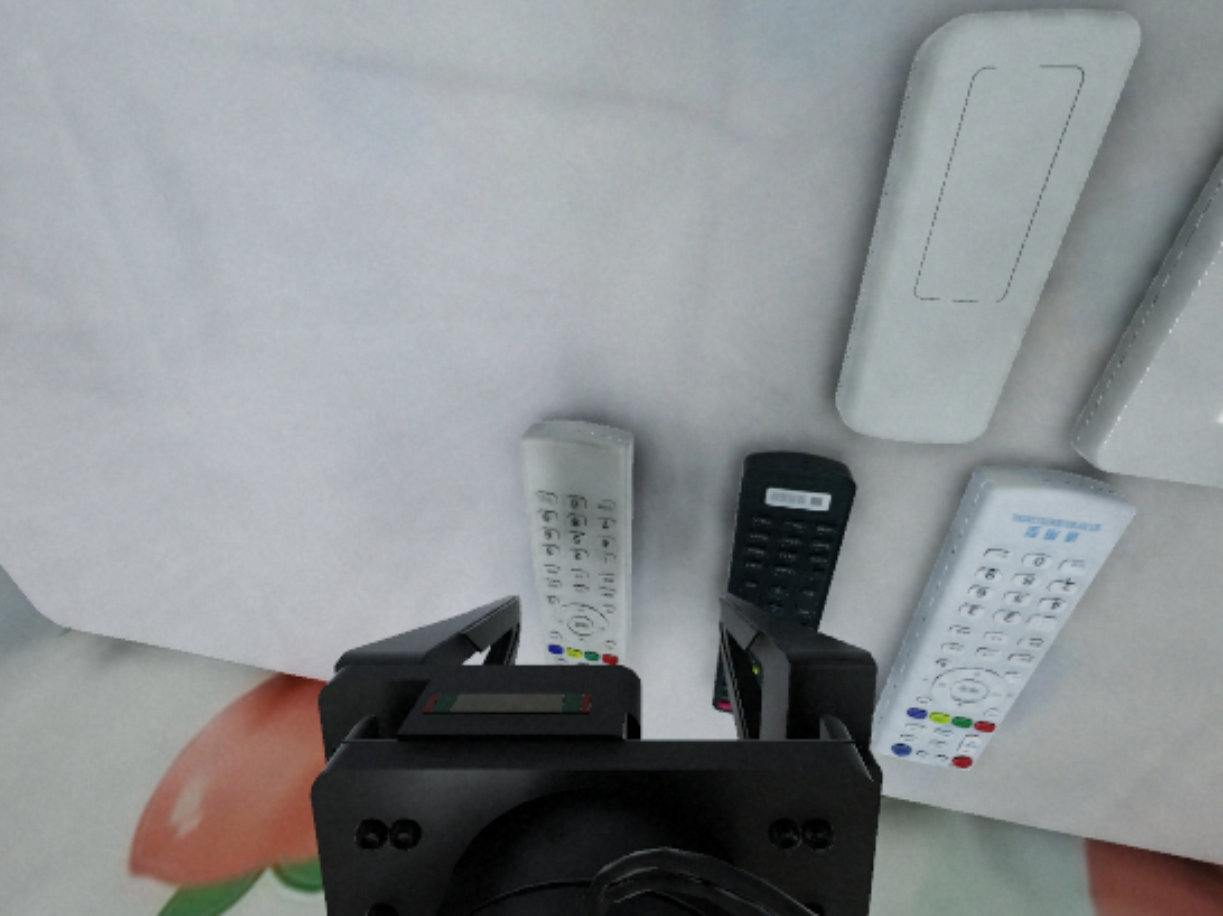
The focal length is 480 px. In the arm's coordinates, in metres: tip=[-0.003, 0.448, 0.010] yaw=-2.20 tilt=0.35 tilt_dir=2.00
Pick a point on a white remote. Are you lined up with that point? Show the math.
White remote: pixel (565, 493)
Where the gripper would land: (647, 518)
Offset right in the picture ≈ -0.033 m
Offset up in the picture ≈ 0.027 m
Picture right, in the arm's axes = (cos(yaw), sin(yaw)) = (cos(-2.20), sin(-2.20)) = (-0.589, -0.808)
Picture up, in the arm's axes = (-sin(yaw), cos(yaw)) = (0.808, -0.589)
Move = offset right · picture right + offset up · picture up = -0.033 · (-0.589, -0.808) + 0.027 · (0.808, -0.589) = (0.041, 0.011) m
Target = tip + move = (-0.003, 0.448) + (0.041, 0.011) = (0.038, 0.459) m
Length of the move = √(0.041² + 0.011²) = 0.042 m
Lined up (within 0.02 m)? 0.042 ≥ 0.02, so no
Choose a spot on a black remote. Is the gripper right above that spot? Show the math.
Black remote: pixel (769, 565)
Where the gripper would land: (647, 518)
Offset right in the picture ≈ 0.060 m
Offset up in the picture ≈ -0.004 m
Picture right, in the arm's axes = (cos(yaw), sin(yaw)) = (cos(-2.20), sin(-2.20)) = (-0.589, -0.808)
Picture up, in the arm's axes = (-sin(yaw), cos(yaw)) = (0.808, -0.589)
Move = offset right · picture right + offset up · picture up = 0.060 · (-0.589, -0.808) + (-0.004) · (0.808, -0.589) = (-0.039, -0.046) m
Target = tip + move = (-0.003, 0.448) + (-0.039, -0.046) = (-0.042, 0.402) m
Length of the move = √((-0.039)² + (-0.046)²) = 0.060 m
Lined up (within 0.02 m)? 0.060 ≥ 0.02, so no
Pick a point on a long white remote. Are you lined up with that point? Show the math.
Long white remote: pixel (988, 567)
Where the gripper would land: (647, 518)
Offset right in the picture ≈ 0.144 m
Offset up in the picture ≈ 0.013 m, ignoring height (the point only appears below the landing spot because of the viewpoint)
Picture right, in the arm's axes = (cos(yaw), sin(yaw)) = (cos(-2.20), sin(-2.20)) = (-0.589, -0.808)
Picture up, in the arm's axes = (-sin(yaw), cos(yaw)) = (0.808, -0.589)
Move = offset right · picture right + offset up · picture up = 0.144 · (-0.589, -0.808) + 0.013 · (0.808, -0.589) = (-0.074, -0.124) m
Target = tip + move = (-0.003, 0.448) + (-0.074, -0.124) = (-0.077, 0.324) m
Length of the move = √((-0.074)² + (-0.124)²) = 0.144 m
Lined up (within 0.02 m)? 0.144 ≥ 0.02, so no
